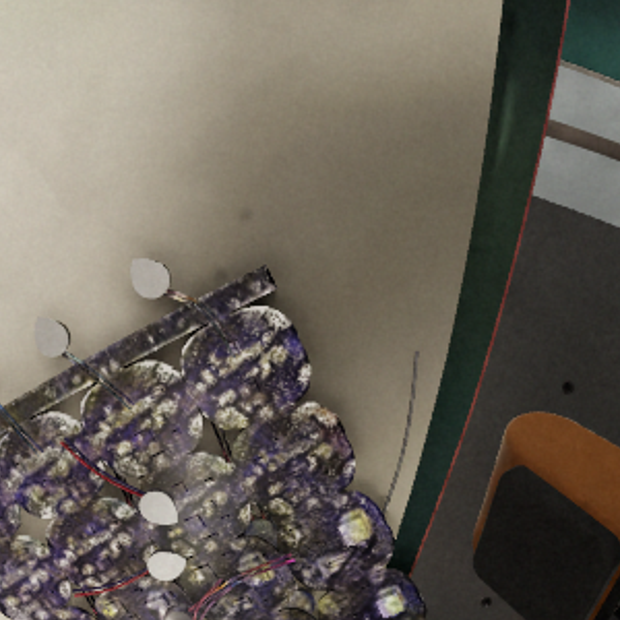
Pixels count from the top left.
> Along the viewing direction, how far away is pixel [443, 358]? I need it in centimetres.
The camera is 13.6 cm from pixel [443, 358].
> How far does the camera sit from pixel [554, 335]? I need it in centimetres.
About 52.6 cm from the camera.
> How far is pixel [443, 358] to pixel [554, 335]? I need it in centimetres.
About 43.2 cm.
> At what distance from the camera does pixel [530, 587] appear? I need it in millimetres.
81 mm from the camera.
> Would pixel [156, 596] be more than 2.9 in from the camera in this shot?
Yes
